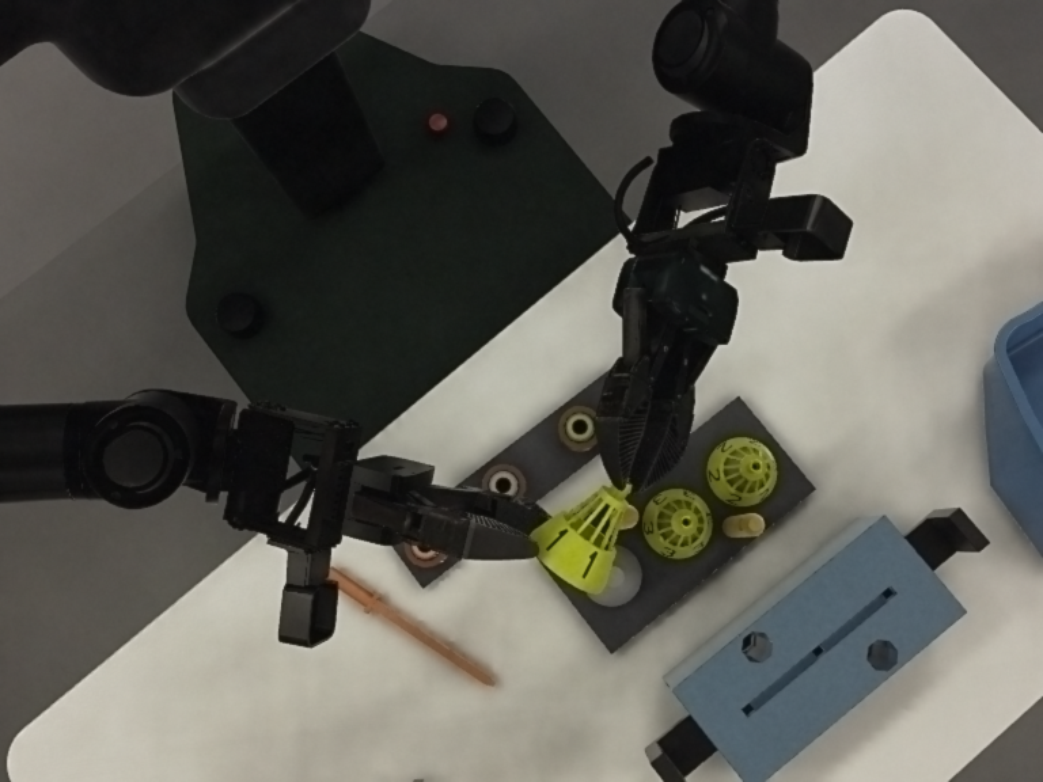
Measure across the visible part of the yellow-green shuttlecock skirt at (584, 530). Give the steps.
Actual size ≈ 5.1 cm
Edges: (547, 521), (616, 538)
Apparent size = sqrt((616 - 547)^2 + (538 - 521)^2) = 71 px
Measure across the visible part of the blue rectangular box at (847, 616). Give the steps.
Actual size ≈ 34.9 cm
Edges: (658, 774), (968, 517)
Apparent size = sqrt((968 - 658)^2 + (774 - 517)^2) = 403 px
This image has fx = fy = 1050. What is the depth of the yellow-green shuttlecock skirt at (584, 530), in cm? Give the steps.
Depth = focal length * actual size / apparent size = 1050 * 5.1 / 71 = 75.4 cm
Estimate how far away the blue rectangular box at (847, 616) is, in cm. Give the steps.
Depth = focal length * actual size / apparent size = 1050 * 34.9 / 403 = 90.9 cm
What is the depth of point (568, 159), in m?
1.567
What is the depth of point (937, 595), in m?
0.917
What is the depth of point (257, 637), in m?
1.021
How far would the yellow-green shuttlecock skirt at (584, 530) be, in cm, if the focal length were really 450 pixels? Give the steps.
Depth = focal length * actual size / apparent size = 450 * 5.1 / 71 = 32.3 cm
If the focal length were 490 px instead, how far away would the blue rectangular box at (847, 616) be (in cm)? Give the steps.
Depth = focal length * actual size / apparent size = 490 * 34.9 / 403 = 42.4 cm
